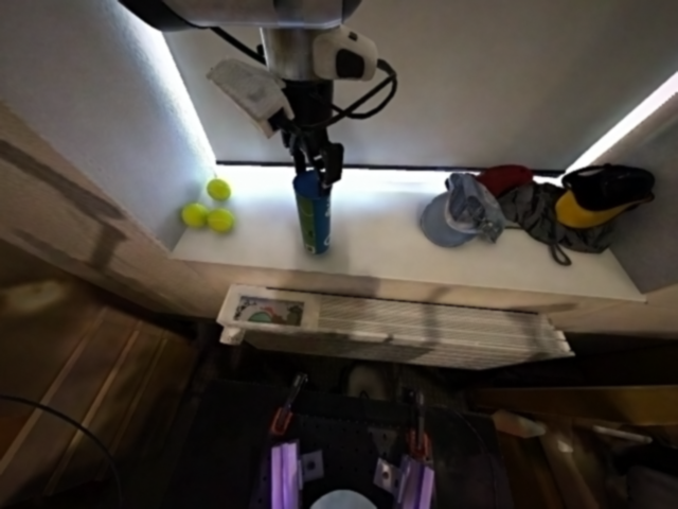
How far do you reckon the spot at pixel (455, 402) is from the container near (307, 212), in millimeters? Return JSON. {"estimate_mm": 1220}
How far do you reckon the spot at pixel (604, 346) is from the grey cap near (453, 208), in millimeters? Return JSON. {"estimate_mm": 1043}
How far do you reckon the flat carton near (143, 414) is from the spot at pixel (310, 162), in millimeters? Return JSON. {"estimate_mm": 1140}
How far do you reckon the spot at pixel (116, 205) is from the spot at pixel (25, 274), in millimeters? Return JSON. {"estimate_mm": 388}
